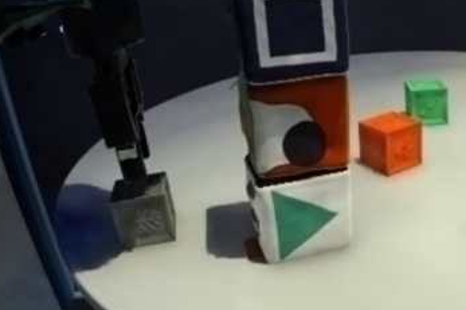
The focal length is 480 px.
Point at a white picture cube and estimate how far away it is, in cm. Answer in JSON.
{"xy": [296, 211], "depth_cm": 38.2}
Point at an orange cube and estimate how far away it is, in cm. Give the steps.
Pixel: (306, 124)
Endpoints: (293, 80), (296, 173)
Size in the image = sqrt((296 - 293)^2 + (173 - 80)^2) = 93 px
Actual size ≈ 7.3 cm
Depth = focal length * actual size / size in the image = 480 * 7.3 / 93 = 37.7 cm
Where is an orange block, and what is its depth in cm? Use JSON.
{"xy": [398, 141], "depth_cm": 50.6}
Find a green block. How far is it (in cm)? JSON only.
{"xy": [425, 102], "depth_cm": 62.1}
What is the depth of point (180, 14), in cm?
124.0
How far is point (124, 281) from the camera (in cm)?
41.8
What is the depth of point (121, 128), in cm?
38.8
